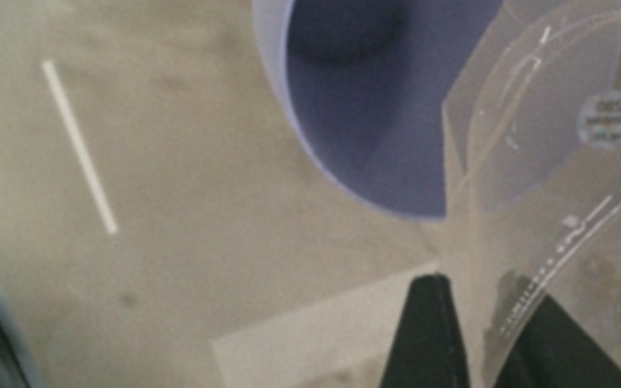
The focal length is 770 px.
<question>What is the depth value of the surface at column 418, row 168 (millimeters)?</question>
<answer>221mm</answer>
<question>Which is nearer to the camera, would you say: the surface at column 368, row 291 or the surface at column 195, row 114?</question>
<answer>The surface at column 195, row 114</answer>
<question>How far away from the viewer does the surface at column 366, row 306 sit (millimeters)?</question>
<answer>347mm</answer>
